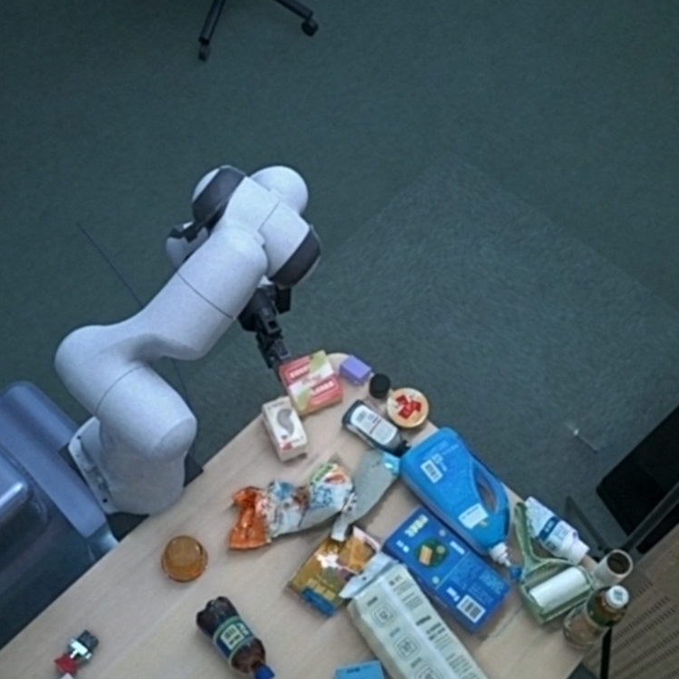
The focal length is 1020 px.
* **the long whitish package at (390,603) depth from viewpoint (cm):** 167
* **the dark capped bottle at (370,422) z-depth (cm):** 186
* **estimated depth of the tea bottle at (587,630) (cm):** 165
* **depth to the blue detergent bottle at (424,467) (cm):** 179
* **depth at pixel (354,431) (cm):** 189
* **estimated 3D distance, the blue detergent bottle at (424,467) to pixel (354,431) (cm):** 17
